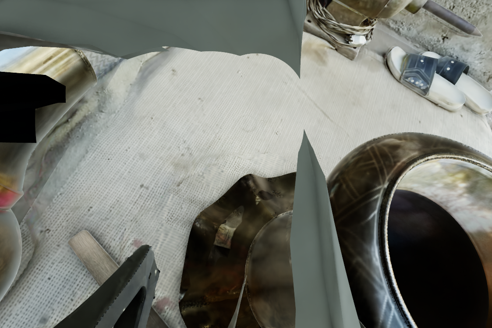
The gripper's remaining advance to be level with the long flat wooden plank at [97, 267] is 16 centimeters.
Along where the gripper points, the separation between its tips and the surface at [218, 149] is 38 centimeters.
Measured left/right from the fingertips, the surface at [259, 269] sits 2 centimeters to the right.
